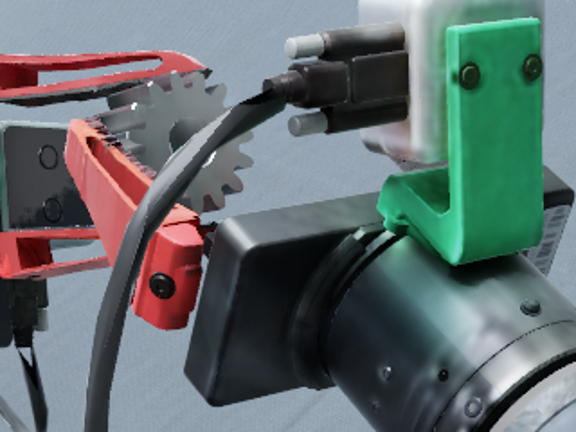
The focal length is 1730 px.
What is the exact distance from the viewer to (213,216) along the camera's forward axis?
83.5 centimetres

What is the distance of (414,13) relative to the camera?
0.396 metres

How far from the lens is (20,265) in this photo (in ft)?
1.708

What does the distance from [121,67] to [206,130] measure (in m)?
0.604

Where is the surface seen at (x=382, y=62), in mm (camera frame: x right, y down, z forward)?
(22, -35, 396)

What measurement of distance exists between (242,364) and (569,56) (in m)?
0.449

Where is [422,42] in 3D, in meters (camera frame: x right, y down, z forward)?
(0.031, -0.040, 0.397)

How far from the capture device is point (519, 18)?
40.9 centimetres

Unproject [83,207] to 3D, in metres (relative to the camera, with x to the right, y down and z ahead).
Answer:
(-0.071, -0.003, 0.607)

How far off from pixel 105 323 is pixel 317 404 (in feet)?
1.157

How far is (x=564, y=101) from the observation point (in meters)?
0.814

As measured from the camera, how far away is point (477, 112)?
1.320 ft

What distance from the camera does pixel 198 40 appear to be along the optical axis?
3.171 ft

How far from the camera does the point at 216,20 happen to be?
3.205 ft

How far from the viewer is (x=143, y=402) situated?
2.455 ft
